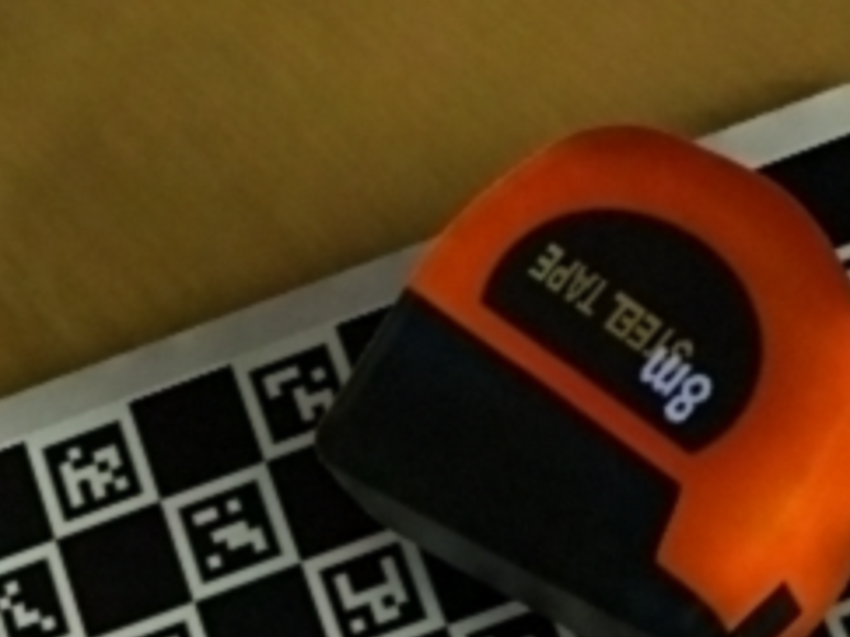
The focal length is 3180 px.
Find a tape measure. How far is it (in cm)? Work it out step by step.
Position in the image: (582, 393)
Edge pixels: (521, 602), (779, 187)
Apparent size = √((779 − 521)² + (602 − 187)²) = 489 px
Actual size ≈ 8.0 cm
Distance = focal length × actual size / apparent size = 3180 × 8.0 / 489 = 52.0 cm
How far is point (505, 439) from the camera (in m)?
0.516
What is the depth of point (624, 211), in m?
0.526
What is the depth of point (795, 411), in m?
0.502
